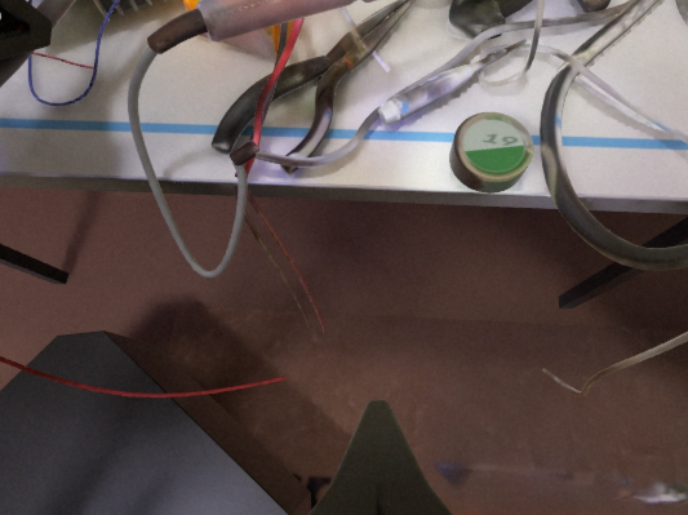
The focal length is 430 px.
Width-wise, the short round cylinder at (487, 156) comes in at 1.9 inches.
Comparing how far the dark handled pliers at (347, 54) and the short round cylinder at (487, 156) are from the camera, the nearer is the short round cylinder.
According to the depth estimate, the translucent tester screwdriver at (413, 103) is 11.4 inches from the camera.
